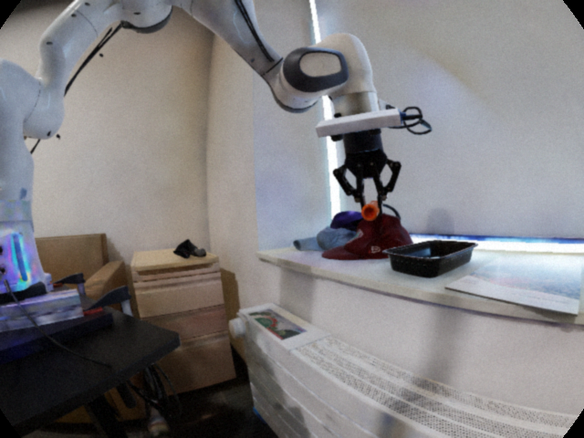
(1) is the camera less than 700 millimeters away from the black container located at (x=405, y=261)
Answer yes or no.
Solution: Yes.
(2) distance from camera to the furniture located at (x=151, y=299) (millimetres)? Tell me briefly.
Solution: The furniture located at (x=151, y=299) sits 826 millimeters from the camera.
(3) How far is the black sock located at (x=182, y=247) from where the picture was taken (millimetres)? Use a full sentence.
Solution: From the viewpoint of this photo, the black sock located at (x=182, y=247) is 1052 millimeters away.
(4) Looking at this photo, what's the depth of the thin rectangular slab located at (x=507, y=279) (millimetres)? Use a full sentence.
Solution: The camera depth at the thin rectangular slab located at (x=507, y=279) is 275 millimeters.
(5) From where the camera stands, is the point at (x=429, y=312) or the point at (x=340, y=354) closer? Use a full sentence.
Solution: Out of the point at (x=429, y=312) and the point at (x=340, y=354), closest to the camera is the point at (x=429, y=312).
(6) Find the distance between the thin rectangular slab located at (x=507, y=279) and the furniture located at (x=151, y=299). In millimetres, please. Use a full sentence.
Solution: The thin rectangular slab located at (x=507, y=279) and the furniture located at (x=151, y=299) are 1105 millimeters apart.
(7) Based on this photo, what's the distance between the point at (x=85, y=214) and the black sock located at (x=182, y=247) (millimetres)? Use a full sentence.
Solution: The vector from the point at (x=85, y=214) to the black sock located at (x=182, y=247) has a length of 760 millimeters.
